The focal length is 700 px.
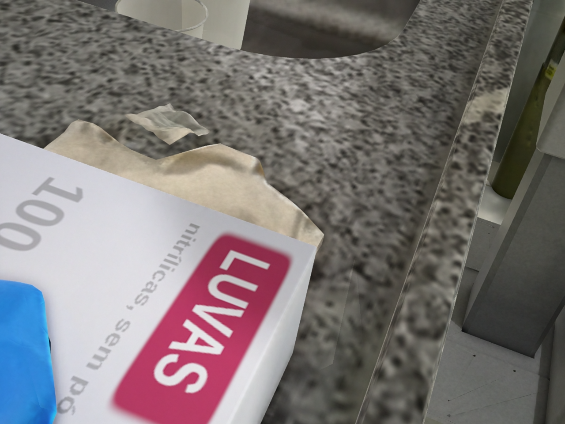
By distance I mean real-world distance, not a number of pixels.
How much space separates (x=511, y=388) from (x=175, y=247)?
982 millimetres

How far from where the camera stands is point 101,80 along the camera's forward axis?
396mm

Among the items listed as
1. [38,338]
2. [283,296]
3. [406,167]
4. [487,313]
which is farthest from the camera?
[487,313]

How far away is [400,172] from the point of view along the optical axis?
1.207ft

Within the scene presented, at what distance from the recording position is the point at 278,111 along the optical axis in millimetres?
396

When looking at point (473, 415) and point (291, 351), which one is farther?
point (473, 415)

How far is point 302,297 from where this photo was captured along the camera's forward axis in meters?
0.232

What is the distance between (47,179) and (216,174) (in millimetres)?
110

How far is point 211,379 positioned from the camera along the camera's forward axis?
0.181m

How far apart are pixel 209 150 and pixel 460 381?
2.781ft

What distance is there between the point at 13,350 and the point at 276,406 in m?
0.111

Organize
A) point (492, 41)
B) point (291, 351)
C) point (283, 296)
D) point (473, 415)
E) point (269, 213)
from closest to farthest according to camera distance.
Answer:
point (283, 296) < point (291, 351) < point (269, 213) < point (492, 41) < point (473, 415)

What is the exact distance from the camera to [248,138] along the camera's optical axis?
373 millimetres

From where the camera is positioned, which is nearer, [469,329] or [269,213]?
[269,213]

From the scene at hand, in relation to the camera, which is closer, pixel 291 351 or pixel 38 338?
pixel 38 338

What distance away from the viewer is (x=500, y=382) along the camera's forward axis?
3.558 feet

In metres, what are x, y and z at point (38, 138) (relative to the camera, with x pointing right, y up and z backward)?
(-0.122, 0.037, -0.349)

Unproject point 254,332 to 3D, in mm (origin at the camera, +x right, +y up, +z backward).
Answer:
(-8, -34, -195)

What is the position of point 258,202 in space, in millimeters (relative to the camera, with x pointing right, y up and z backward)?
(-11, 5, -323)

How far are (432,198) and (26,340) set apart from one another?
23.3 centimetres

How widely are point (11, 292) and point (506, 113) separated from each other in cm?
184.5

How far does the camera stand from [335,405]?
0.255 metres

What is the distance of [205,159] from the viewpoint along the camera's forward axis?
33.7cm
